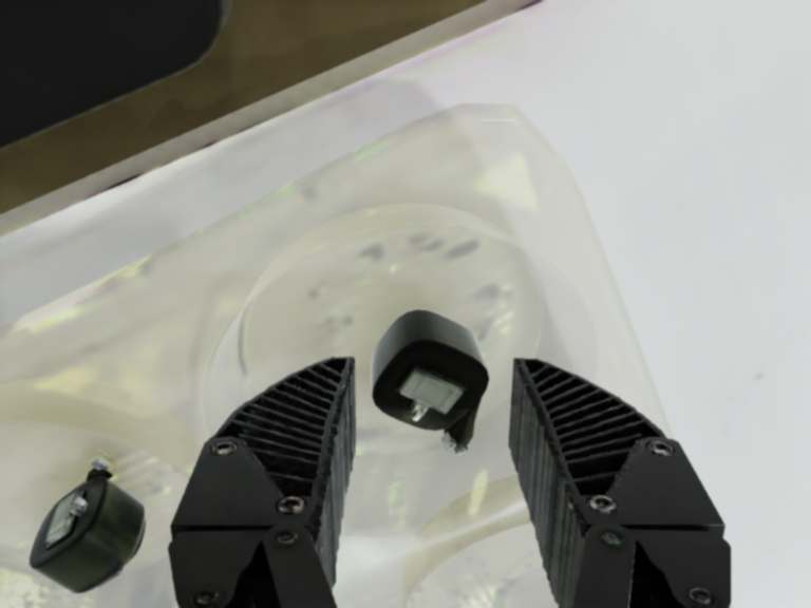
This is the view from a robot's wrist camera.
how far is the point at (x=85, y=547) away from the gripper tips
Measure in cm.
11.7 cm
Sideways and up-down adjustment to point the claw at the point at (x=85, y=540)? Measure in cm.
10.3 cm to the left, then 5.2 cm down
Say how far the tool tip is from the point at (x=427, y=377). Measure in cm.
1.2 cm
What advance is still needed to bring the fingertips level with the point at (x=85, y=540)? Measure in cm.
0.9 cm
